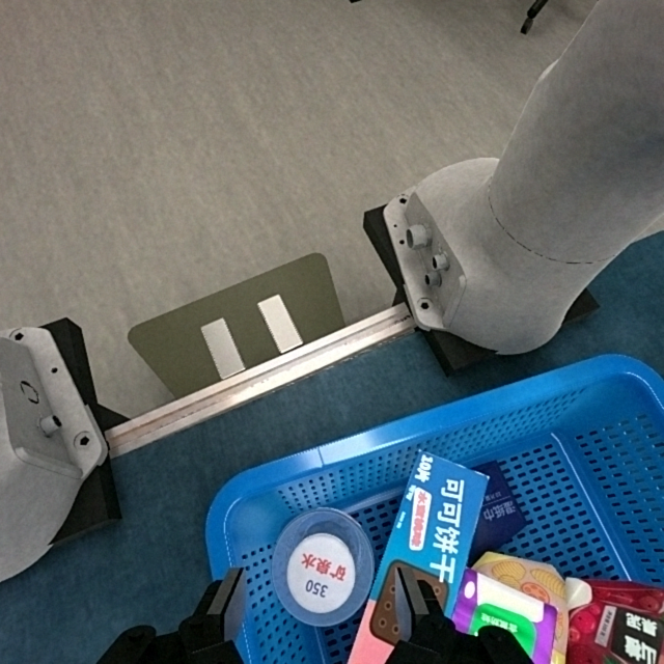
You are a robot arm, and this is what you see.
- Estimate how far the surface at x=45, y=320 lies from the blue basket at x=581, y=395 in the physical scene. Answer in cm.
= 140.6
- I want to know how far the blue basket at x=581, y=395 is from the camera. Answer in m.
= 0.347
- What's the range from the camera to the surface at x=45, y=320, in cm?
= 127.4
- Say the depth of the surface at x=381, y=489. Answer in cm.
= 38.5
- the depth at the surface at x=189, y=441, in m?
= 0.408
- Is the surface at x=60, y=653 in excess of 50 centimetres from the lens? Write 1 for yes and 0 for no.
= 0
